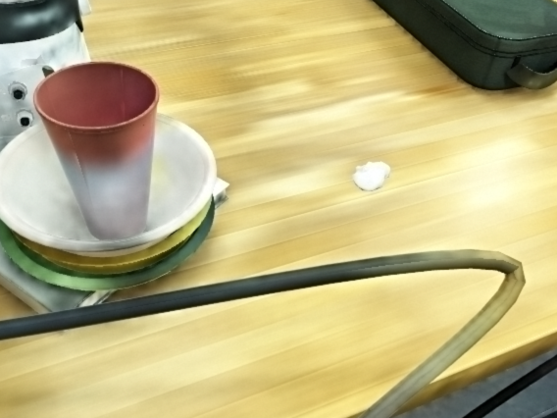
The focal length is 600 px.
real distance the cup at pixel x=105, y=185 to the dark green case at pixel x=482, y=26: 53 centimetres.
pixel x=146, y=153 depth estimate: 45 centimetres.
camera depth of the dark green case at pixel x=482, y=26: 75 centimetres.
range offset pixel x=528, y=45 behind the cup at pixel x=105, y=185: 30 centimetres.
pixel x=311, y=3 observed depth: 93 centimetres.
spatial distance pixel x=43, y=355 to pixel x=147, y=177: 16 centimetres.
pixel x=147, y=177 depth: 47 centimetres.
pixel x=43, y=355 depth (from camera): 45 centimetres.
